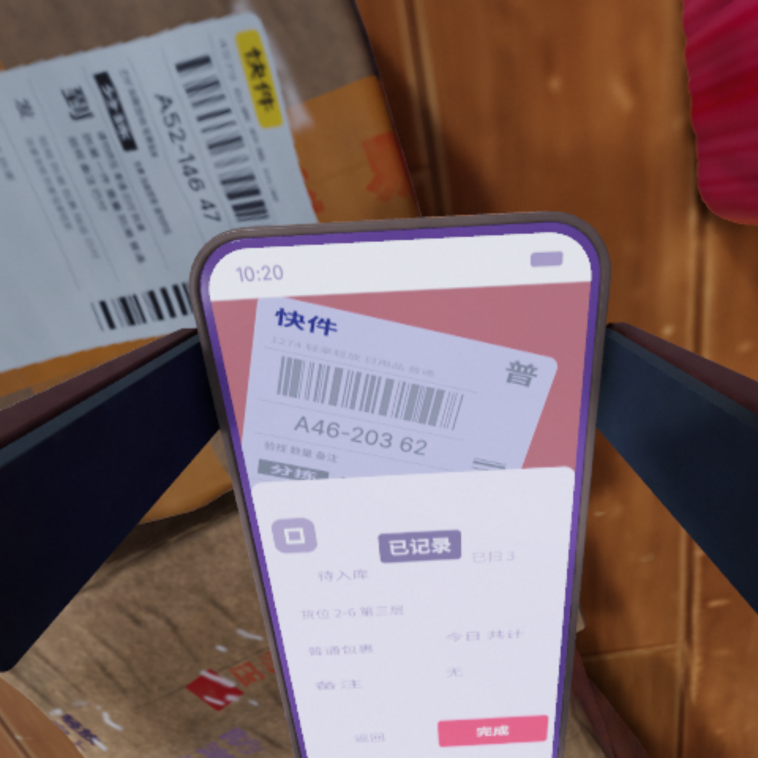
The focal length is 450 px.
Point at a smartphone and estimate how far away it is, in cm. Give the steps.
Location: (341, 444)
Endpoints: (232, 484), (590, 484)
Size in the image = 590 - 232 = 358 px
True size ≈ 7.8 cm
Distance = focal length · true size / size in the image = 450 · 7.8 / 358 = 9.8 cm
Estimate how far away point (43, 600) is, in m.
0.049
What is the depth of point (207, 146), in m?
0.128
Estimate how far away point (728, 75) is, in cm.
20.4
